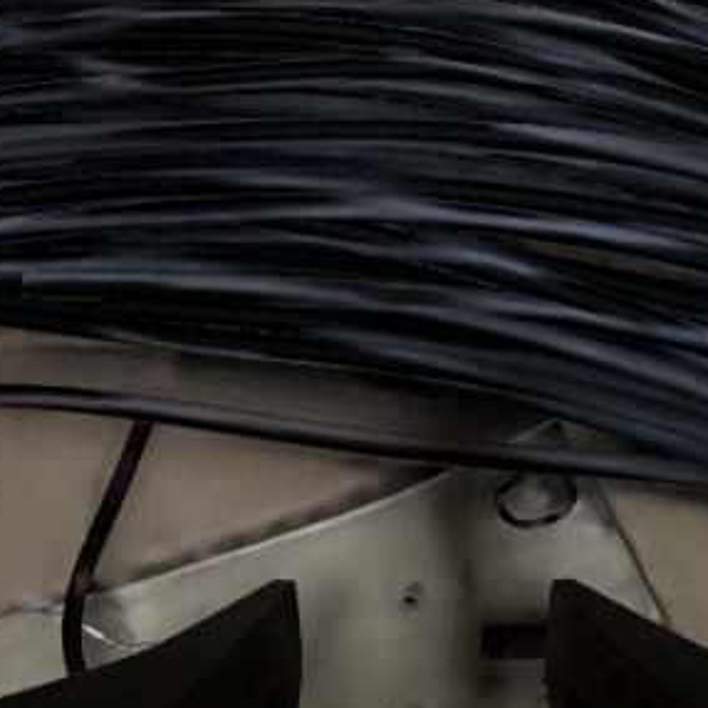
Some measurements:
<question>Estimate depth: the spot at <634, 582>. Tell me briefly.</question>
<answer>Roughly 13.0 cm.</answer>
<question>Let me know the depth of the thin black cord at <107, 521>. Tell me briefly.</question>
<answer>Roughly 13.7 cm from the viewpoint.</answer>
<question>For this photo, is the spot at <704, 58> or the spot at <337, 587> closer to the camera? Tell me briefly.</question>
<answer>Closer: the spot at <704, 58></answer>
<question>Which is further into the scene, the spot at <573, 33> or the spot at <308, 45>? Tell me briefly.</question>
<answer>The spot at <308, 45>, by depth.</answer>
